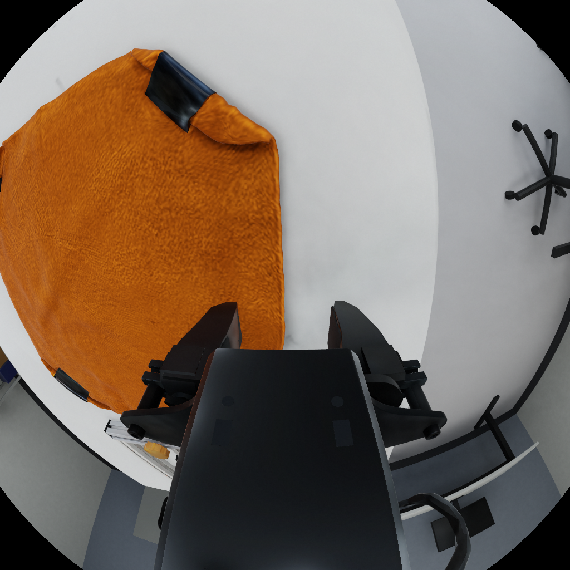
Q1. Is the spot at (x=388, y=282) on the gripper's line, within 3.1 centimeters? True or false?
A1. False.

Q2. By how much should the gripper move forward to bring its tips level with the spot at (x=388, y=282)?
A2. ~2.8 centimeters.

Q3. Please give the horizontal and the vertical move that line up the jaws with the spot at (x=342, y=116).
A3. Right: 2.8 centimeters, up: 9.4 centimeters.

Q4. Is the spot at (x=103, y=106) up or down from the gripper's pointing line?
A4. Up.

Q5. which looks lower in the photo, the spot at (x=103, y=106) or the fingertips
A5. The fingertips.

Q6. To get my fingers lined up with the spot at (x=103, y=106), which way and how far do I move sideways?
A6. Left: 10.1 centimeters.

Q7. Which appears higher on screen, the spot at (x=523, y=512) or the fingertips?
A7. The fingertips.

